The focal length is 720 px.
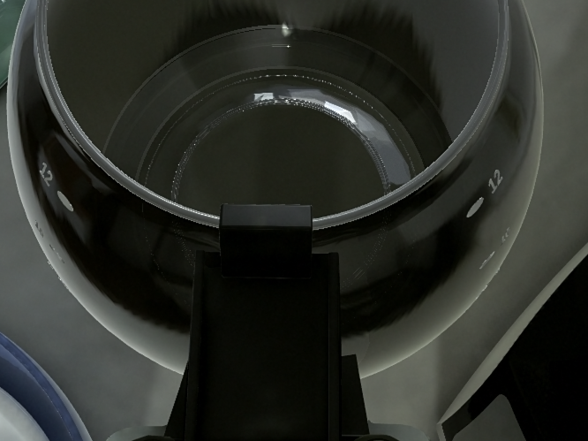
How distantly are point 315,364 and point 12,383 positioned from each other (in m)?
0.154

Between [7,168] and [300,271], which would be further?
[7,168]

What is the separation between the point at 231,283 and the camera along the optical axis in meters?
0.136

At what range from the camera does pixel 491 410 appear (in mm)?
224

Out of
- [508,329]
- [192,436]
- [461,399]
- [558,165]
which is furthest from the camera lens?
[558,165]

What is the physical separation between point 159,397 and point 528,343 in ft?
0.431

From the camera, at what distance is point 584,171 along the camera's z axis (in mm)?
286

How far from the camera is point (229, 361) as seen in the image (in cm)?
13.2

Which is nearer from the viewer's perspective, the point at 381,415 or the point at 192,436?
the point at 192,436

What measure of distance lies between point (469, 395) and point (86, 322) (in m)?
0.142

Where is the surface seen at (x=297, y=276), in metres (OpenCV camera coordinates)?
(0.001, 0.010, 0.134)

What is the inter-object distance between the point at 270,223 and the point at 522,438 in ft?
0.434

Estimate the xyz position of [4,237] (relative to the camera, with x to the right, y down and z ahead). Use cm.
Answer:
(-11.3, 0.7, 28.2)

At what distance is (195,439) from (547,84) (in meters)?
0.232

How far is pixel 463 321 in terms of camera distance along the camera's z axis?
26.9 centimetres

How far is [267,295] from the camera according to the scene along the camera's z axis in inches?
5.32

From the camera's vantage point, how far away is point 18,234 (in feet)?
0.925

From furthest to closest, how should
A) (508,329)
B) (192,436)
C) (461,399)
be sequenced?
(508,329), (461,399), (192,436)

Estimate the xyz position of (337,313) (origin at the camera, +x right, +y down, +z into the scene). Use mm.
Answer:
(8, 17, 133)

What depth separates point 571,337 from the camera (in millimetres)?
222

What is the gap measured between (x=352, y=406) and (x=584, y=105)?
7.96 inches

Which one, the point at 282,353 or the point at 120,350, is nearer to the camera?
the point at 282,353

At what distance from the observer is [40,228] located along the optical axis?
0.566 ft
